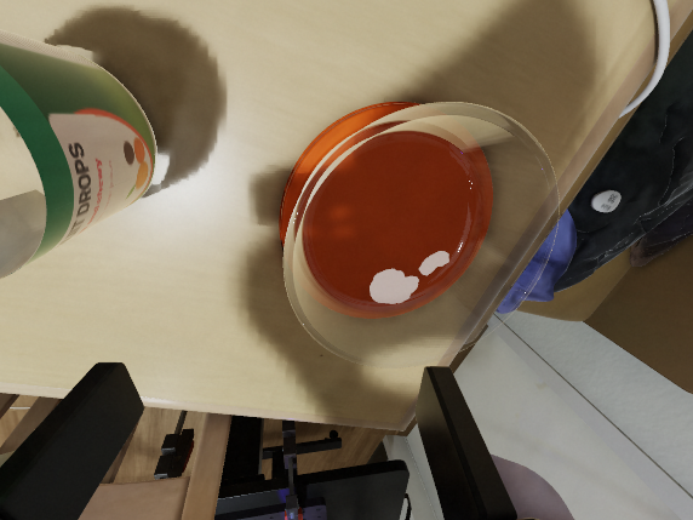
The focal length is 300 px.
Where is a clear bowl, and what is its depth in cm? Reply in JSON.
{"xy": [390, 239], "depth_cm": 21.4}
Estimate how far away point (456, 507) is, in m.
0.062
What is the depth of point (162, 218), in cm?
20.0
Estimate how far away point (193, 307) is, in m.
0.237
